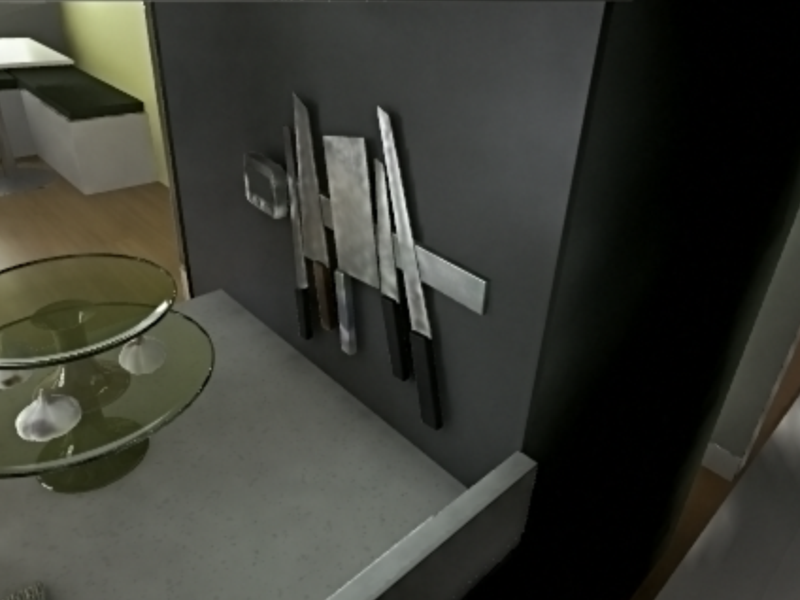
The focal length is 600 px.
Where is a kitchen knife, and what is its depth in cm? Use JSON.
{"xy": [414, 297], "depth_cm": 63.8}
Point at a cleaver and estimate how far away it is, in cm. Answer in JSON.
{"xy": [342, 163], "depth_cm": 65.7}
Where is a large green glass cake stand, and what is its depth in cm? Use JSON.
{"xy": [106, 446], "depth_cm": 55.7}
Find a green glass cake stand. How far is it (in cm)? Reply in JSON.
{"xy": [57, 299], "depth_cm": 60.4}
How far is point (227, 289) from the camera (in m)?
1.011
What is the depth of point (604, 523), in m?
1.039
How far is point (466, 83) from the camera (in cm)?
51.6
